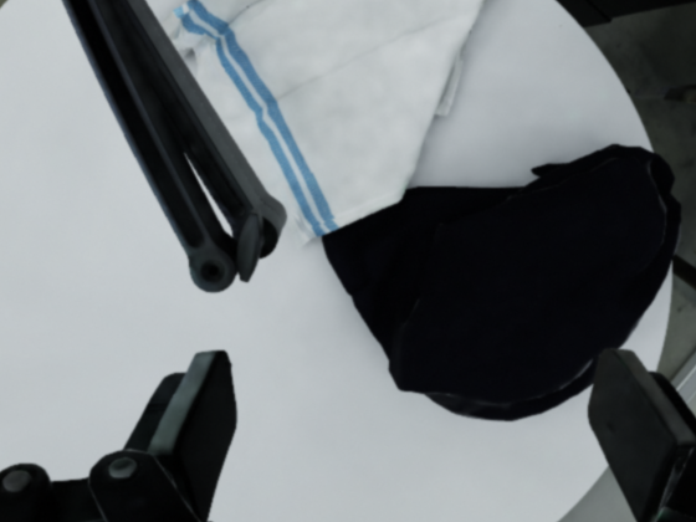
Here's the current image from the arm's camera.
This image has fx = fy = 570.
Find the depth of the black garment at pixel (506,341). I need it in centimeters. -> About 48.0cm
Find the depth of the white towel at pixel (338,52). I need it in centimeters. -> About 45.0cm
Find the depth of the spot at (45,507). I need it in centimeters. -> About 7.7cm
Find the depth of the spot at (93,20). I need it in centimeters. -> About 27.2cm
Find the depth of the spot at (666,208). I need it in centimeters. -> About 47.8cm
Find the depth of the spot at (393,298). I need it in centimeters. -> About 54.3cm
